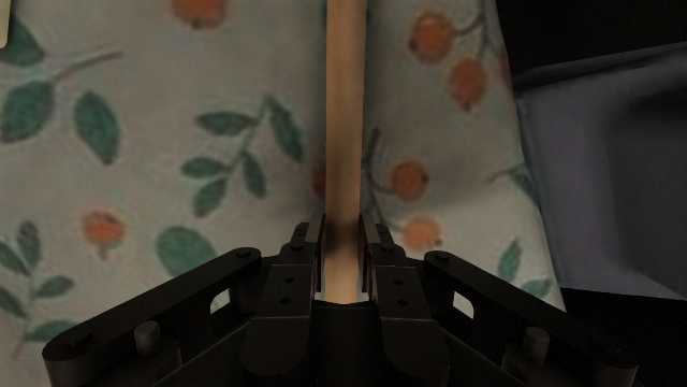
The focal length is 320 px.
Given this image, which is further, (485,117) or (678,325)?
(678,325)

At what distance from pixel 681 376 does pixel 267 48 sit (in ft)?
1.697

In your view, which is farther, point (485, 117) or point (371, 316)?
point (485, 117)

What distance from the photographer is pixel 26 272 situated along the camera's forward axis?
6.87 inches

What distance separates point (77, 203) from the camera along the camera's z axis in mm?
165

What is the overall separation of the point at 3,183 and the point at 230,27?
0.140m

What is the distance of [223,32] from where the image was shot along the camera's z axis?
14.7 centimetres

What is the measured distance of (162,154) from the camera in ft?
0.527

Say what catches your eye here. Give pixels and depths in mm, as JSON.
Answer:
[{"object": "wooden stick", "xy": [348, 42], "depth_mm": 127}]

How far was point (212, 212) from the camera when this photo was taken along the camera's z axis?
17.0cm

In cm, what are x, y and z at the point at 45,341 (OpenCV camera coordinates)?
(-17.4, 8.6, 18.7)

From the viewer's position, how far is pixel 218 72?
0.151 meters

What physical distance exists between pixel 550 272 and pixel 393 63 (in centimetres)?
15.3

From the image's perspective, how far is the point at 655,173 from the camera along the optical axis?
0.297 m

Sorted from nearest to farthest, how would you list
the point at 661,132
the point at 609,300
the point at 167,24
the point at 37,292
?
1. the point at 167,24
2. the point at 37,292
3. the point at 661,132
4. the point at 609,300

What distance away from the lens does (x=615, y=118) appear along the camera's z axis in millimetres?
324

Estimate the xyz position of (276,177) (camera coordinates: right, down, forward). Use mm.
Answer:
(-35, -8, 166)

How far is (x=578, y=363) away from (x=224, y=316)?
0.100m
